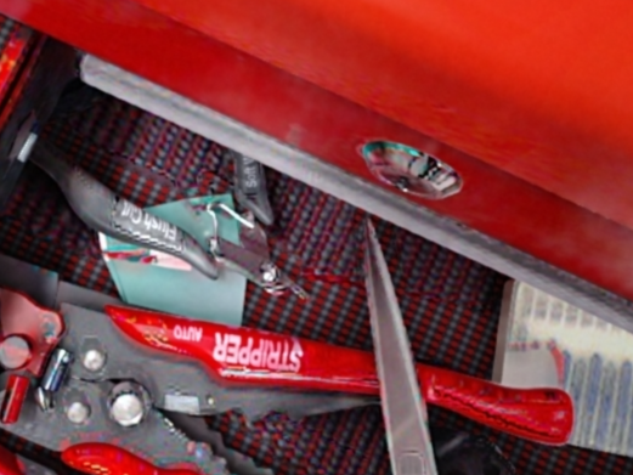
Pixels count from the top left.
**How much distance separates the camera from the red handled wire stripper located at (91, 407)? Tell me briefly.**
It's roughly 223 mm from the lens.

**Distance between the spot at pixel (122, 316) and the spot at pixel (482, 241) please
Tell me briefly.**
About 111 mm apart.

**From the camera, how far is the spot at pixel (569, 30)? Tell me briefly.**
About 97 mm.

**From this vantage point, how far off is the spot at pixel (294, 312)? Tell me briefly.**
The depth is 249 mm.

